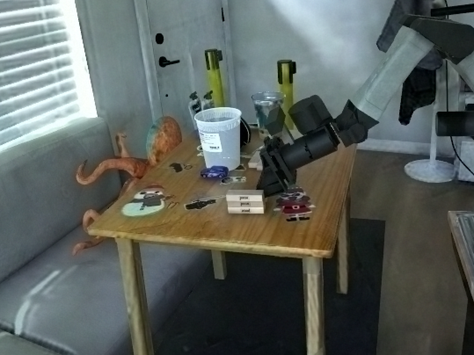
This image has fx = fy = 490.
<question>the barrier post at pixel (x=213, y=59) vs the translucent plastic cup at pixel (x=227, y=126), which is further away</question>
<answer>The barrier post.</answer>
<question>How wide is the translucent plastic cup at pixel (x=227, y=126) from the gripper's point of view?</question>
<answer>Around 0.3ft.</answer>
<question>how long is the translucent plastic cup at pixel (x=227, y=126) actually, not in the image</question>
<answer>Around 0.5ft.</answer>
